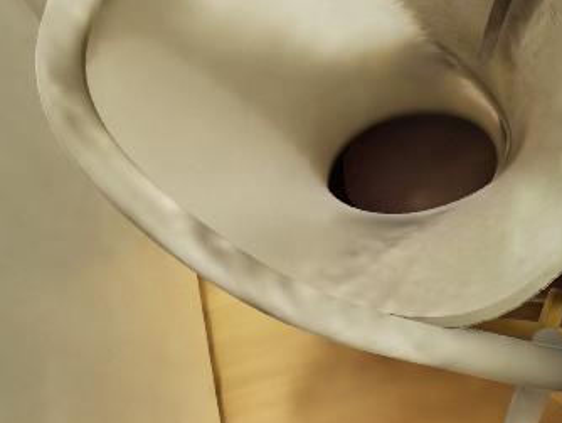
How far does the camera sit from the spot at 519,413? 7.6 inches
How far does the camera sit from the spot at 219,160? 8.2 inches
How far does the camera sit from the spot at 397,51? 12.1 inches
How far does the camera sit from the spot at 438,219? 8.3 inches
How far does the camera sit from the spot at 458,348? 6.5 inches
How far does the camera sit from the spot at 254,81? 9.7 inches
